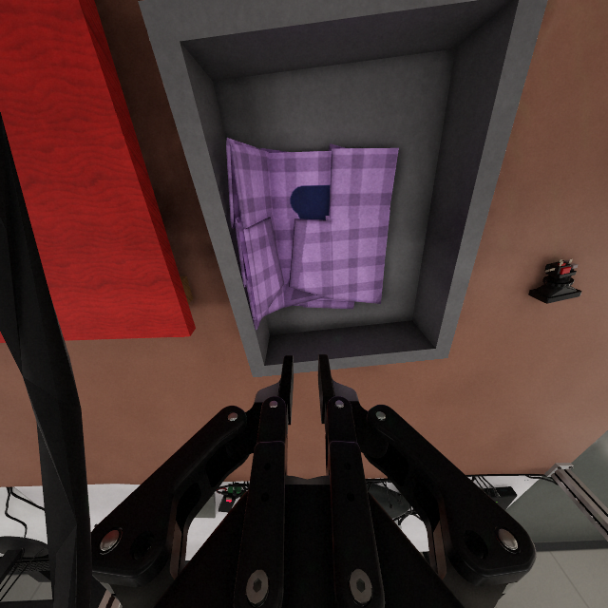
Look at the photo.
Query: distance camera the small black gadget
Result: Around 34.0 centimeters
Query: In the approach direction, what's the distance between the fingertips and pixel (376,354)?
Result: Around 14.2 centimeters
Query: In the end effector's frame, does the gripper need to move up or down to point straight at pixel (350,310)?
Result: Down
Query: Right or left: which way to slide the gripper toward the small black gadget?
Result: Right
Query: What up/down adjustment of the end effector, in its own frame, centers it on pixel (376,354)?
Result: 10.1 centimeters down
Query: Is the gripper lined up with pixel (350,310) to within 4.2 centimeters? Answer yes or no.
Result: No
